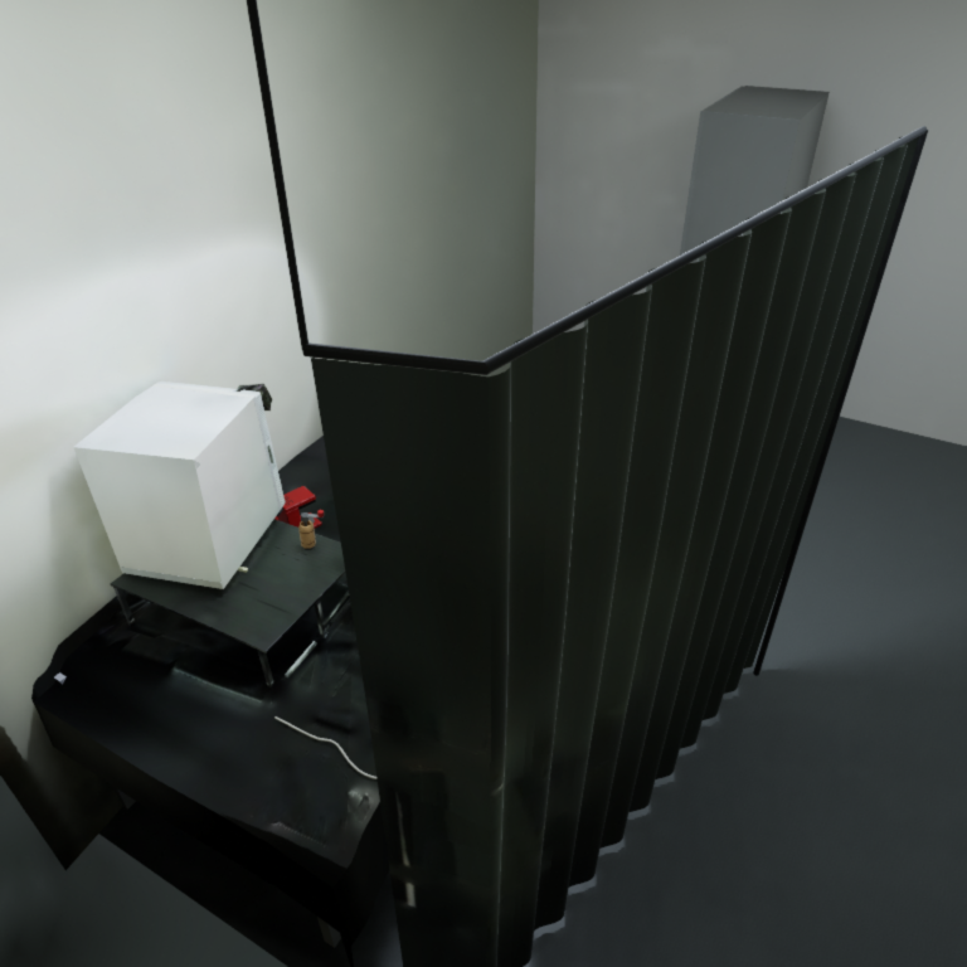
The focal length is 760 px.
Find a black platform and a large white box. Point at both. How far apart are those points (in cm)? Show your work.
Black platform: pixel (247, 601), depth ≈ 227.2 cm
Large white box: pixel (150, 492), depth ≈ 211.5 cm
Difference across the image ≈ 39.3 cm
Depth difference = 227.2 - 211.5 = 15.7 cm
Straight-line distance = √(difference across the image² + depth difference²) = √(39.3² + 15.7²) = 42.3 cm
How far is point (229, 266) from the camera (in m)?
2.588
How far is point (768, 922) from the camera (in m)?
2.377
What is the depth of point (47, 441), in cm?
209.9
